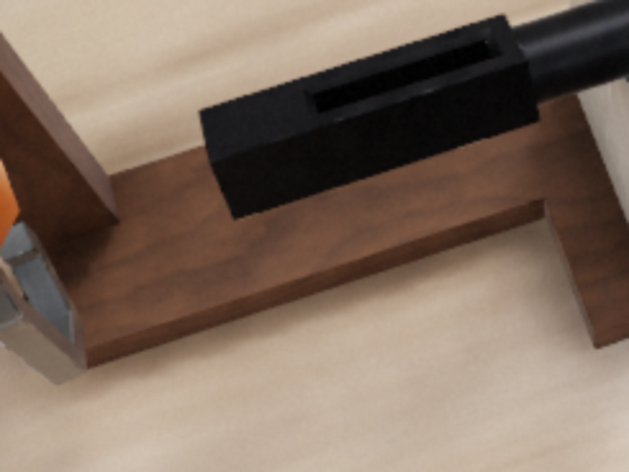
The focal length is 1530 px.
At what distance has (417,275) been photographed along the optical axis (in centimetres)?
27.2

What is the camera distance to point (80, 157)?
0.839 feet

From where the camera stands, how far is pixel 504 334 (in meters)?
0.266

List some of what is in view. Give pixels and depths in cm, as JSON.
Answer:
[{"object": "banded rod", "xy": [396, 129], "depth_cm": 21.4}]

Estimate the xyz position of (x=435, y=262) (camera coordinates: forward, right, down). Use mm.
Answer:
(272, 21, 5)

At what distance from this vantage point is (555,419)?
10.21 inches

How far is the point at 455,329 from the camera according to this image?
268 mm

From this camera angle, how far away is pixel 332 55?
29.0 cm

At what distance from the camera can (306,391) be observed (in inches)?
10.56

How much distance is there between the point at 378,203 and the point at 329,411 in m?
0.037

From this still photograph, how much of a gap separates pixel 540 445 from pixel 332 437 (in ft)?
0.117

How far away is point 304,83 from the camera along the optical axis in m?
0.218

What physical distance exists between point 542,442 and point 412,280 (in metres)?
0.037

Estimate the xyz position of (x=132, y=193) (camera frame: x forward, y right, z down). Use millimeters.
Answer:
(275, -32, -7)

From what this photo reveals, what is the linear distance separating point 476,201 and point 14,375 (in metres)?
0.086

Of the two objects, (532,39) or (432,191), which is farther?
(432,191)
